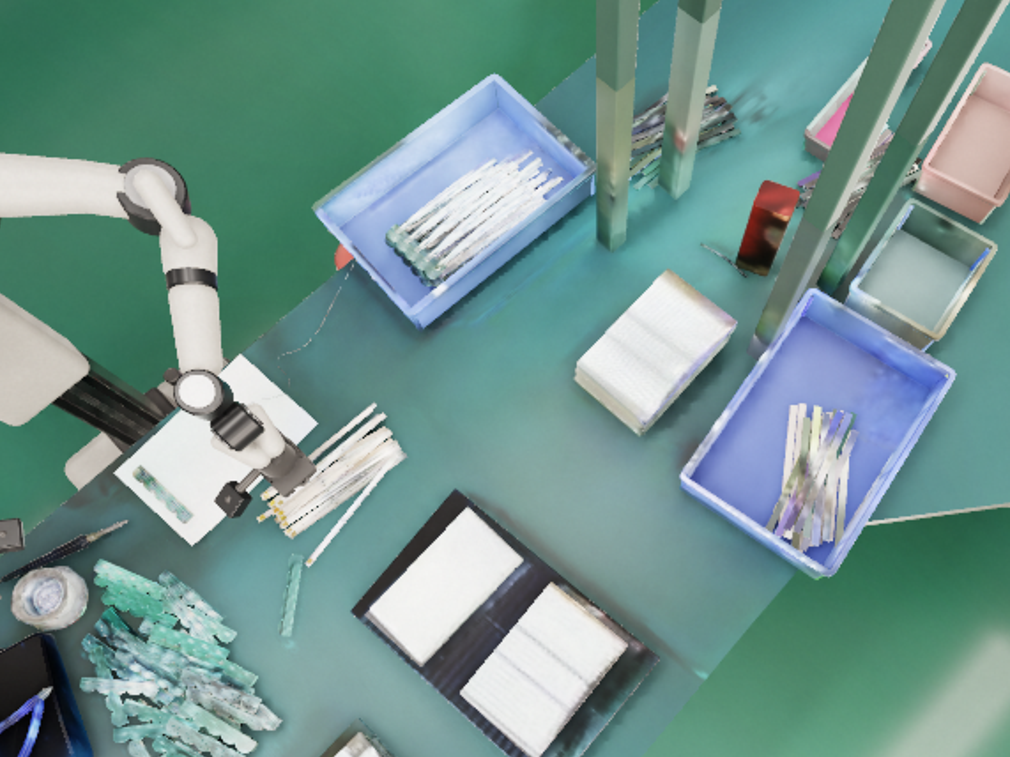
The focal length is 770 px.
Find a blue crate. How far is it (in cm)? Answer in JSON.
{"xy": [851, 375], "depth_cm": 137.9}
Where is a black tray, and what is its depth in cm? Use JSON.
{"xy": [630, 667], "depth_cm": 120.0}
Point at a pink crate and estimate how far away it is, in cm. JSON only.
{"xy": [973, 142], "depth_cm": 151.9}
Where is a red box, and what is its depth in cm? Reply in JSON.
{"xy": [777, 206], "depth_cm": 126.7}
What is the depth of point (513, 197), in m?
1.447
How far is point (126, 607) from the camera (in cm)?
125.8
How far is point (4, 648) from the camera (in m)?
1.230
